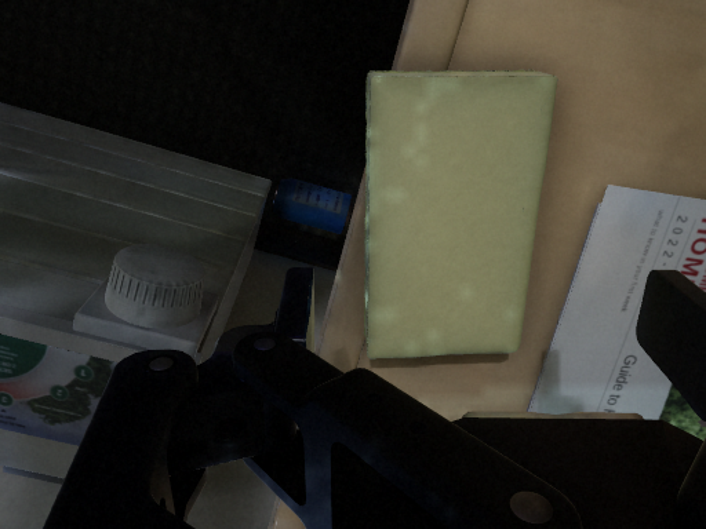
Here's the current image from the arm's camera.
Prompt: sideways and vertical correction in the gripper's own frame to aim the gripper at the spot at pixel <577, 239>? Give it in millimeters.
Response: Shift 64 mm to the right and 20 mm down.

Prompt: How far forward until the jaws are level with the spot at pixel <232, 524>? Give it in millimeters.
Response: Still 171 mm.

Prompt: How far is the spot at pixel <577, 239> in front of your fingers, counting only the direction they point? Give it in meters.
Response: 0.09 m or so.

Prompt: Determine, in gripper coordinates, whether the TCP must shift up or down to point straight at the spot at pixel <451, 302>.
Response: To aim directly at the spot at pixel <451, 302>, the end effector must shift, in its own frame, down.

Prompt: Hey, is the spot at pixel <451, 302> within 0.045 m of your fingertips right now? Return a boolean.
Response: False

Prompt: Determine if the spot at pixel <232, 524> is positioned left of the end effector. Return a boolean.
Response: True

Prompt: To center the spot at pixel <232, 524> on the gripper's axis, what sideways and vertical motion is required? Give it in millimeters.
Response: The in-plane displacement from the gripper axis to the spot at pixel <232, 524> amounts to 123 mm to the left and 280 mm down.

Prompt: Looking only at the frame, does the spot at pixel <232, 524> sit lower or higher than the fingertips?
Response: In the frame, the spot at pixel <232, 524> appears lower than the fingertips.

